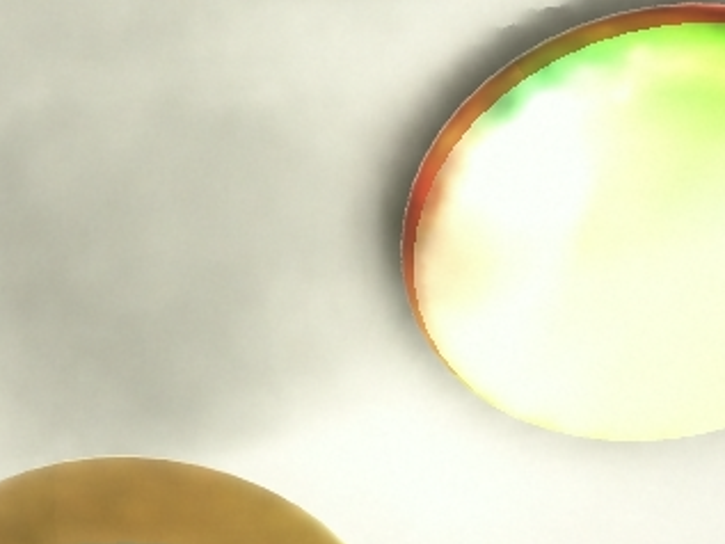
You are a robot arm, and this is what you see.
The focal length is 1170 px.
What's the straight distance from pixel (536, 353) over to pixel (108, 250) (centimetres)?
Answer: 6.5 cm
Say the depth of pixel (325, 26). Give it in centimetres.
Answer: 15.9 cm
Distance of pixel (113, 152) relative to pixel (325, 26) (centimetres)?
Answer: 3.5 cm
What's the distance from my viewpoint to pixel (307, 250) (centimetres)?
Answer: 17.7 cm
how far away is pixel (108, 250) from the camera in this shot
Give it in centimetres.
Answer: 17.3 cm
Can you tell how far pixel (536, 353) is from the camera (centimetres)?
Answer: 17.9 cm
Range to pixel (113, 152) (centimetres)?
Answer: 16.5 cm
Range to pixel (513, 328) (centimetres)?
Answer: 17.7 cm
